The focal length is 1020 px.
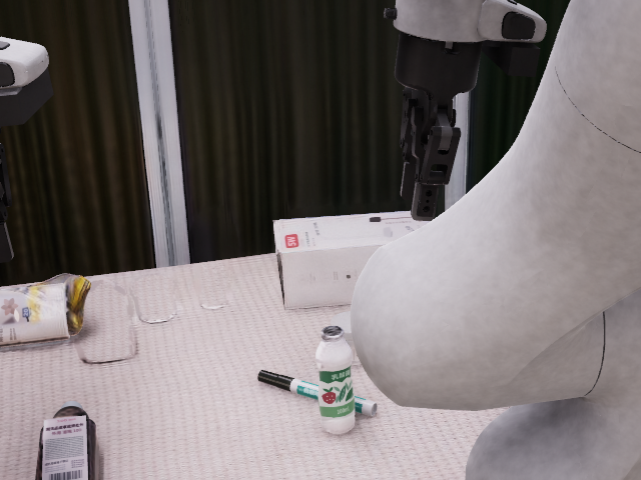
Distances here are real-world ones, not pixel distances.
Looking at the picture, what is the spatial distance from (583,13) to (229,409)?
773 millimetres

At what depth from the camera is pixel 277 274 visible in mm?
1401

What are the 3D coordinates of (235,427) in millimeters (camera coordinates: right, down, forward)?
(-90, 199, 1077)

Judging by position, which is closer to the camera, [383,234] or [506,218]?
[506,218]

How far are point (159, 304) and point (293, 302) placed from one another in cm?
17.9

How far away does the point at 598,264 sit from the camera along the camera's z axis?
18.92 inches

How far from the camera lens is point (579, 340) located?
547mm

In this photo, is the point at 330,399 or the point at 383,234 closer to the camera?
the point at 330,399

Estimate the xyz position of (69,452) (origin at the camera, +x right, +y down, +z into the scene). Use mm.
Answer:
(-241, 205, 977)

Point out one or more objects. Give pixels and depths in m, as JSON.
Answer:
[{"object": "black cylinder", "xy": [281, 383], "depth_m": 1.132}]

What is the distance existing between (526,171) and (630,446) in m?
0.20

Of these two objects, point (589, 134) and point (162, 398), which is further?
point (162, 398)

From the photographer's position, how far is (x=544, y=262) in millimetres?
496

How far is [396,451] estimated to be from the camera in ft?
3.38

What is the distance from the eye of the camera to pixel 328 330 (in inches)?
40.64

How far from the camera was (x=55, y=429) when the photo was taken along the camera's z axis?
39.86 inches

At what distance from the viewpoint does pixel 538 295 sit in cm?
50.7

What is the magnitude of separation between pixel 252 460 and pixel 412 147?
35.5cm
